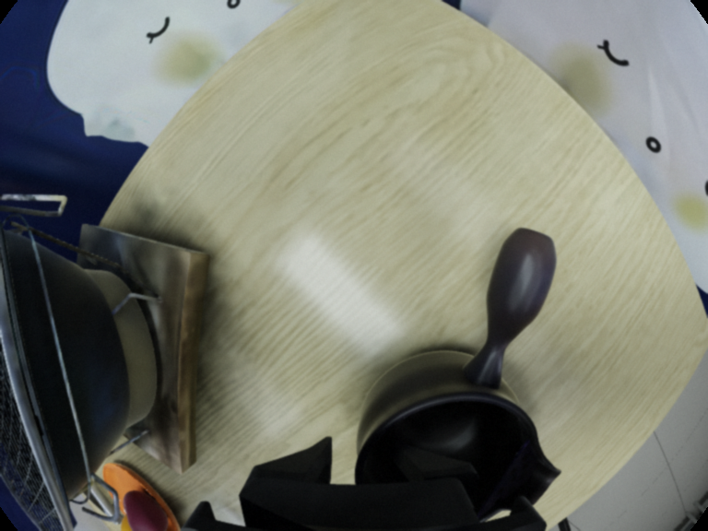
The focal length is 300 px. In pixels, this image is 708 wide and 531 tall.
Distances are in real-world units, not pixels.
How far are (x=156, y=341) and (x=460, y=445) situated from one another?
26.2 centimetres

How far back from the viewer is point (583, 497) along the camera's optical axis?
169 millimetres

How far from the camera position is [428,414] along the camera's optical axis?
0.195 metres

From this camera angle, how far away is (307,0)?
228 mm

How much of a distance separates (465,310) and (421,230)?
6.5 centimetres

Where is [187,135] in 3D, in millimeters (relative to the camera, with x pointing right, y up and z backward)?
(-165, 129, -241)

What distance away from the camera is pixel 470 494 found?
0.075m

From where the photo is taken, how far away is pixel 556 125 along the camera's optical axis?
18.9 centimetres

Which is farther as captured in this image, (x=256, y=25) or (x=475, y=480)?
(x=256, y=25)

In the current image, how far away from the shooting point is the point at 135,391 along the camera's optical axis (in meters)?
0.168

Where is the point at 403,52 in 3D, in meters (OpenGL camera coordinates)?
(0.043, 0.188, -0.210)

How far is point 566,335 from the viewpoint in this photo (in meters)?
0.185

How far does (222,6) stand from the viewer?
0.182m

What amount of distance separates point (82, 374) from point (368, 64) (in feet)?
1.010

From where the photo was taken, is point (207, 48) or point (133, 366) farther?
point (207, 48)

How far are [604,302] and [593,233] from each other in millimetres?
58

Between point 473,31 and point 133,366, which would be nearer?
point 133,366
